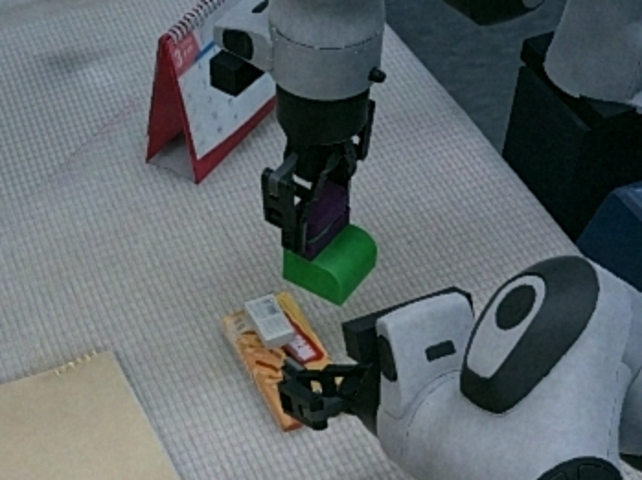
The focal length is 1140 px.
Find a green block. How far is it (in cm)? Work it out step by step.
Position in the image: (333, 276)
Endpoints: (312, 292), (344, 228)
Span in the image = √((344 - 312)² + (292 - 228)²) = 72 px
Actual span ≈ 6.4 cm
Distance = focal length × actual span / span in the image = 1140 × 6.4 / 72 = 101.3 cm
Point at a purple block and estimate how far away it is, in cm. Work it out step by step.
Position in the image: (335, 197)
Endpoints: (307, 259), (343, 187)
Span in the image = √((343 - 307)² + (259 - 187)²) = 80 px
Actual span ≈ 7.2 cm
Distance = focal length × actual span / span in the image = 1140 × 7.2 / 80 = 102.6 cm
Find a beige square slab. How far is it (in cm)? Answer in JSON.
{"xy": [54, 458], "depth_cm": 102.8}
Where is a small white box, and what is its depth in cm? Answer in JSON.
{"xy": [273, 320], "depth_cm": 110.5}
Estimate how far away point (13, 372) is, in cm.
110.0
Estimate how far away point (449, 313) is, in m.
0.77
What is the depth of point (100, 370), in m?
1.10
